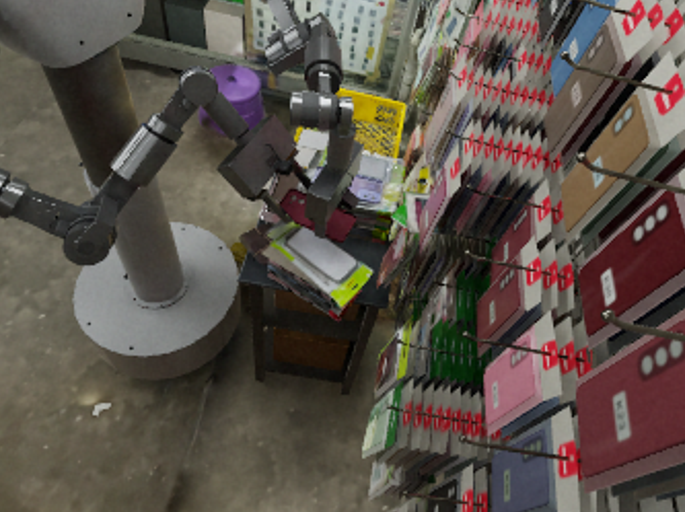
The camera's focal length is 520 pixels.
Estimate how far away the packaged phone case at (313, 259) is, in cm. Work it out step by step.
Physical size ≈ 22.0 cm
Edges: (279, 235), (357, 289)
Size in the image = √((357 - 279)² + (289 - 235)²) = 95 px
Distance = focal length · physical size / size in the image = 520 · 22.0 / 95 = 120.4 cm
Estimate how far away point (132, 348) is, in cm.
161.4
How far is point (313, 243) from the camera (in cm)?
117.5
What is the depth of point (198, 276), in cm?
180.4
